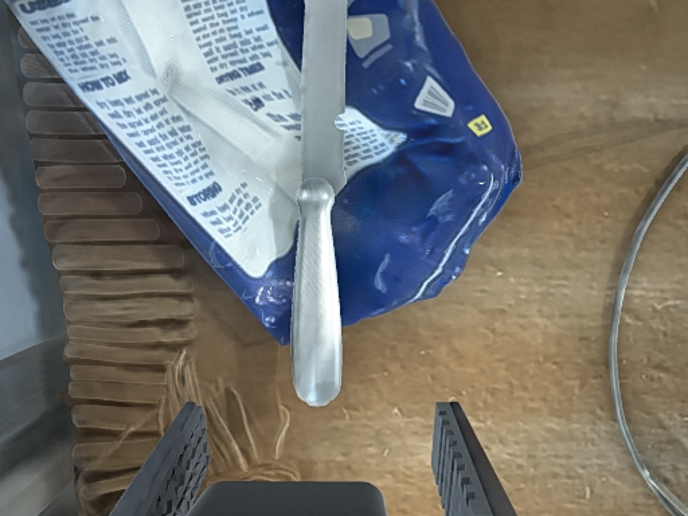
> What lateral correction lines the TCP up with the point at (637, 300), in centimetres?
It comes to 17.8 centimetres right.
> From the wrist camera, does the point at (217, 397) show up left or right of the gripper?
Looks like left.
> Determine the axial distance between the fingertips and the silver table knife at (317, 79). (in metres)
0.089 metres more.
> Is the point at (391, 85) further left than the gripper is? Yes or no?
no
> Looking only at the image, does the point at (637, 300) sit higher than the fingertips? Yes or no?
Yes.
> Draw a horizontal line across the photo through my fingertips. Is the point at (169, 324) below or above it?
In the photo, the point at (169, 324) is above the fingertips.
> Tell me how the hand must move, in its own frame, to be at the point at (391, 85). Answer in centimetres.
Go 2.9 centimetres right, 11.1 centimetres up and 9.6 centimetres forward.
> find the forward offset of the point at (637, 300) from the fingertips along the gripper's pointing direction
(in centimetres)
Around 11.1 centimetres forward.
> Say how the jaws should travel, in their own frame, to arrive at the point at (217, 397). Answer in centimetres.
The TCP reaches the point at (217, 397) after a tool-frame translation of 6.5 centimetres left, 5.1 centimetres down and 8.7 centimetres forward.
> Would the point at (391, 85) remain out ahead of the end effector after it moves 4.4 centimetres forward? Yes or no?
yes
